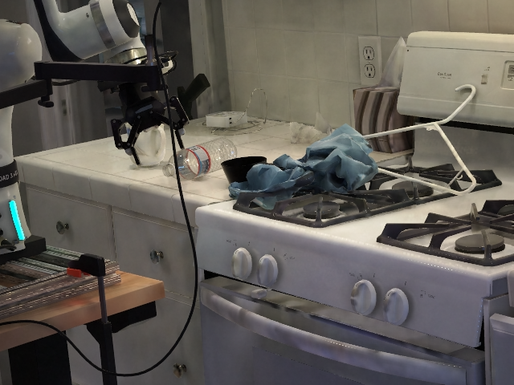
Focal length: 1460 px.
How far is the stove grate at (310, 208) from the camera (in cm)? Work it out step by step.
Real span ≈ 31.6 cm
Endpoints: (241, 212), (415, 202)
Span in the image = √((415 − 241)² + (212 − 202)²) = 174 px
Distance = focal length × real span ÷ span in the image = 1460 × 31.6 ÷ 174 = 265.1 cm
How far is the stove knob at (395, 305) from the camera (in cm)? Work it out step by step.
Real span ≈ 5.8 cm
Endpoints: (395, 288), (395, 325)
Span in the image = 325 − 288 = 37 px
Distance = focal length × real span ÷ span in the image = 1460 × 5.8 ÷ 37 = 228.9 cm
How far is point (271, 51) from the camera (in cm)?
352.6
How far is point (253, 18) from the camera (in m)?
3.559
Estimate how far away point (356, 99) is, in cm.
311.1
